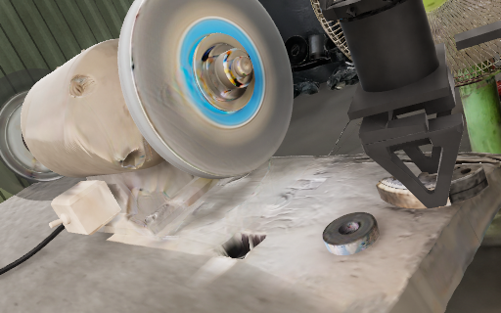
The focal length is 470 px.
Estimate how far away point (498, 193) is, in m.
0.407
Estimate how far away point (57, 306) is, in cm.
52.4
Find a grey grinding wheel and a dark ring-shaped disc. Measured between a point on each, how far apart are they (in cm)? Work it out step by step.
Grey grinding wheel: at (184, 75), depth: about 42.4 cm
Dark ring-shaped disc: at (344, 229), depth: about 39.8 cm
Offset in the image plane: about 19.5 cm
Depth offset = 42.4 - 39.8 = 2.6 cm
Total distance = sqrt(offset in the image plane^2 + depth offset^2) = sqrt(19.5^2 + 2.6^2) = 19.7 cm
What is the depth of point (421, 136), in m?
0.314
